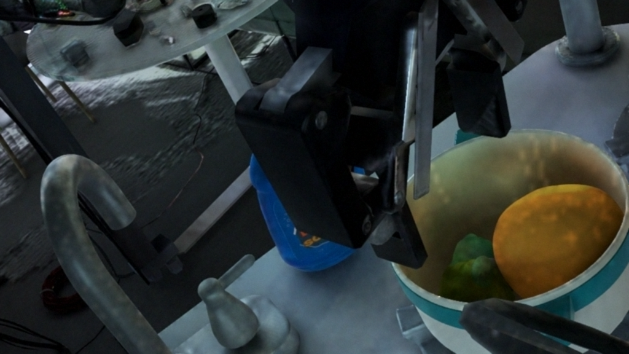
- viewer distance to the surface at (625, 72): 57.4 cm.
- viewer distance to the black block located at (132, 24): 205.1 cm.
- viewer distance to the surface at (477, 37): 28.7 cm.
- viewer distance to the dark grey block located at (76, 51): 208.2 cm.
